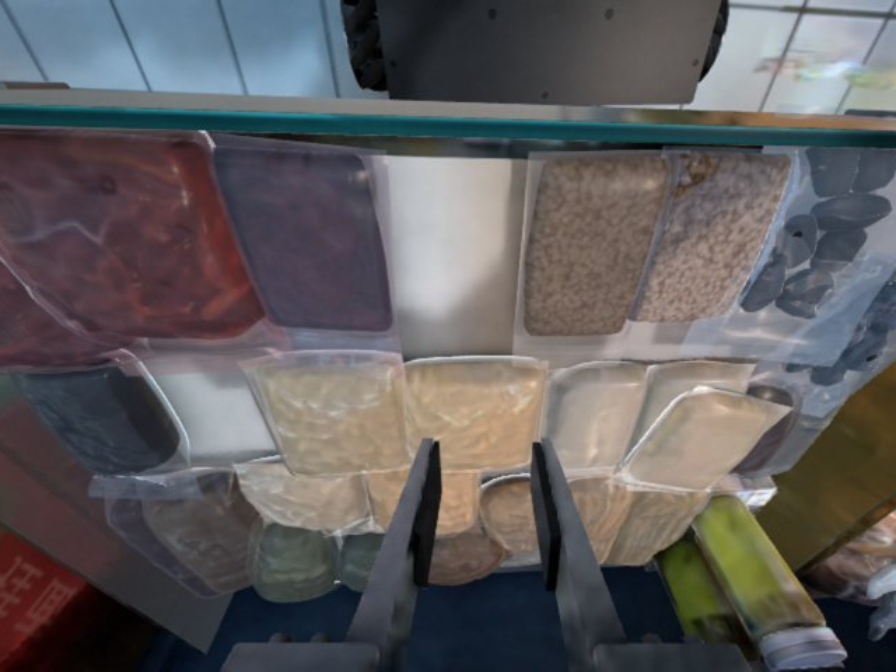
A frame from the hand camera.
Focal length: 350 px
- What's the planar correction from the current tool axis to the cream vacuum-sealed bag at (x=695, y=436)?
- right 0.158 m / down 0.069 m
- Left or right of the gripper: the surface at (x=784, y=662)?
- right
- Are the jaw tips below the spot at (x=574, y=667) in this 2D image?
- no
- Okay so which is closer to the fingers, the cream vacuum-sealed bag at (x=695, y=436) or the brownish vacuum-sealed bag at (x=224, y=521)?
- the cream vacuum-sealed bag
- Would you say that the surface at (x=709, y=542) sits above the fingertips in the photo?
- no
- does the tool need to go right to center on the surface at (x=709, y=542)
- yes
